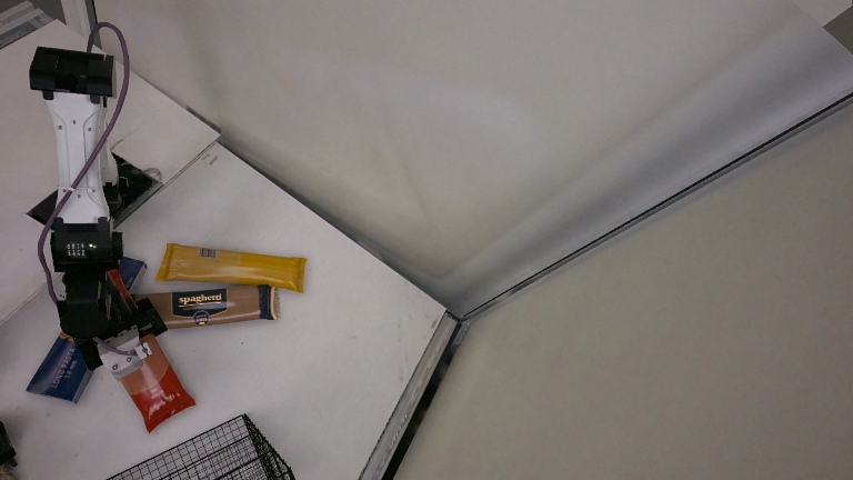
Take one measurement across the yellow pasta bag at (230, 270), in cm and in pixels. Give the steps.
Real span ≈ 7.0 cm
Endpoints: (229, 283), (232, 251)
Span in pixels = √((232 - 229)² + (283 - 251)²) = 32 px
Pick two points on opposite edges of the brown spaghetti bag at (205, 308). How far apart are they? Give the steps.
Real span ≈ 7.2 cm
Endpoints: (204, 290), (207, 325)
Span in pixels = √((207 - 204)² + (325 - 290)²) = 35 px
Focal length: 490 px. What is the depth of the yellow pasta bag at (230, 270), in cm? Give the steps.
Depth = focal length × real span / span in pixels = 490 × 7.0 / 32 = 107.2 cm
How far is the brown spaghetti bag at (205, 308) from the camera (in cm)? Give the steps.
Depth = focal length × real span / span in pixels = 490 × 7.2 / 35 = 100.8 cm
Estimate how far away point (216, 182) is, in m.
1.137
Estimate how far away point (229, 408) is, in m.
0.959
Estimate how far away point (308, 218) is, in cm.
120.0
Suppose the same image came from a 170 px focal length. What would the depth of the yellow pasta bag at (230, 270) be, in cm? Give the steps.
Depth = focal length × real span / span in pixels = 170 × 7.0 / 32 = 37.2 cm
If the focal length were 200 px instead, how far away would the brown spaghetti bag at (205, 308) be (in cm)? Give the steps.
Depth = focal length × real span / span in pixels = 200 × 7.2 / 35 = 41.1 cm
